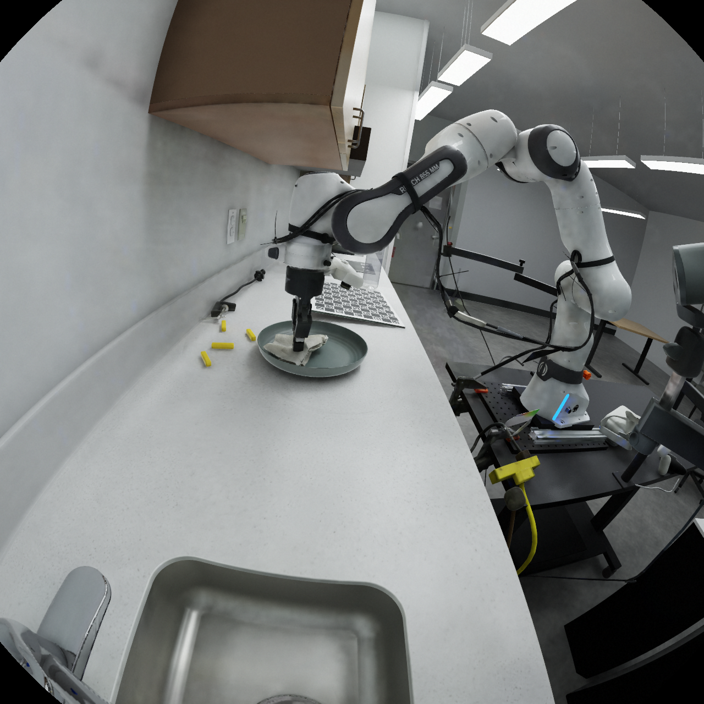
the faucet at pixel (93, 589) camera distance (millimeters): 170
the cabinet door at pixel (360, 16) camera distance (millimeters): 298
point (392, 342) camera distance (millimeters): 853
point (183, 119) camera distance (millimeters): 429
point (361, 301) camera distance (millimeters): 1097
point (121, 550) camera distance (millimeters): 231
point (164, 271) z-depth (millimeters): 579
